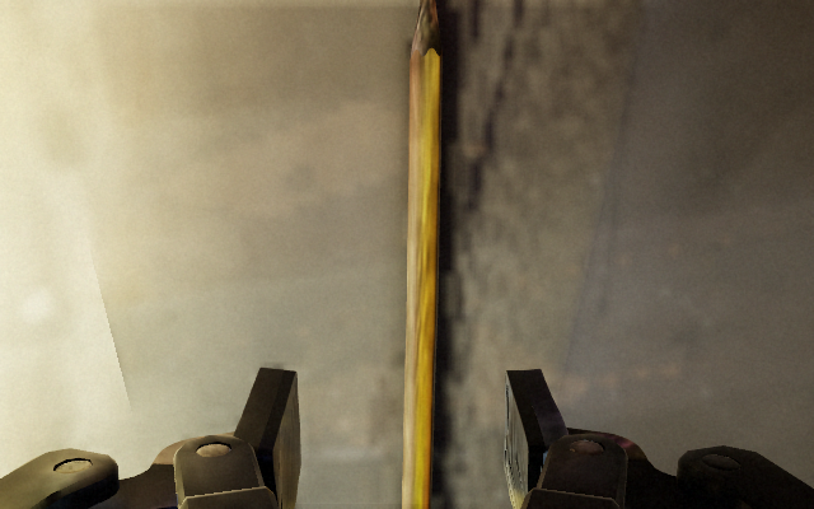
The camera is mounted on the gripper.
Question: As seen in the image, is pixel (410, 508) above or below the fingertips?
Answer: below

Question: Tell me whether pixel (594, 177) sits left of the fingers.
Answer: no

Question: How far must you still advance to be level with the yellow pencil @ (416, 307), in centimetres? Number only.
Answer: 4.7

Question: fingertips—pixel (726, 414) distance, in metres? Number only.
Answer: 0.102

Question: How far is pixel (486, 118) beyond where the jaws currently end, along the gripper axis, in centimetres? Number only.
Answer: 5.3

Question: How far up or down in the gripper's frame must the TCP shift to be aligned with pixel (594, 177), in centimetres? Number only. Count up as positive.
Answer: 3.9

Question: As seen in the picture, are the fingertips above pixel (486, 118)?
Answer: no

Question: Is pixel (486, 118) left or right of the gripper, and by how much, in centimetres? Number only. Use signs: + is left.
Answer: -2.0

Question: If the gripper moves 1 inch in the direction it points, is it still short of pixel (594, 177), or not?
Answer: yes

